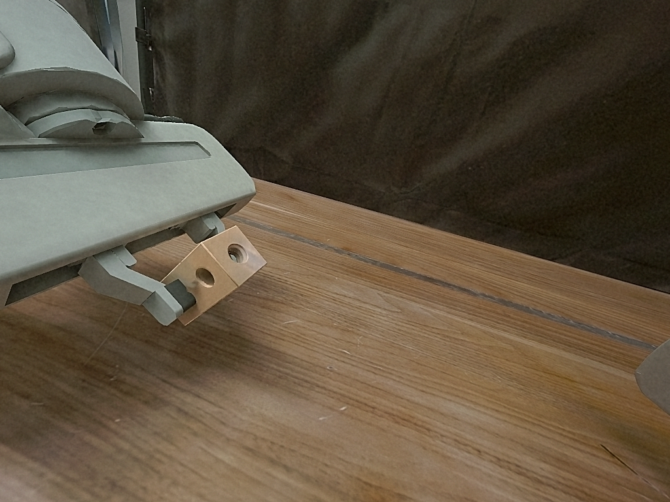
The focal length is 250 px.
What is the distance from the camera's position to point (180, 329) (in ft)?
0.75

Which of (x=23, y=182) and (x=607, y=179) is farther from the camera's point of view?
(x=607, y=179)

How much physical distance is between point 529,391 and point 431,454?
0.441 ft

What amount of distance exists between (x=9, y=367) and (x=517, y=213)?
767 millimetres

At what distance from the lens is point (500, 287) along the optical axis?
0.42m

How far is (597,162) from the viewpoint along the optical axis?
501mm

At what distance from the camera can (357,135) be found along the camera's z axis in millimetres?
608

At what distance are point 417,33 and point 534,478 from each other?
2.218 feet

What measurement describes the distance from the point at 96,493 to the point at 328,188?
0.63 m

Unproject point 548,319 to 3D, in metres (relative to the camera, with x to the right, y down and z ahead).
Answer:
(0.300, 0.097, 0.357)

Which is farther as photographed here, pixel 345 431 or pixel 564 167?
pixel 564 167

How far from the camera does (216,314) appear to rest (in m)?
0.25

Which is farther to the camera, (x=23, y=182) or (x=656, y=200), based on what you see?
(x=656, y=200)

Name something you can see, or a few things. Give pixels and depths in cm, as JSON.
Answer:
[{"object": "wooden block", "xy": [216, 268], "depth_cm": 13.3}]

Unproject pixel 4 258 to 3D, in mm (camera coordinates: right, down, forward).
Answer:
(-119, 3, 91)

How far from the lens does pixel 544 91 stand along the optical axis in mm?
483

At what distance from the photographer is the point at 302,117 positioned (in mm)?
634

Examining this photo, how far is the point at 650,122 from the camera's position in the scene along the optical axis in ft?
1.51
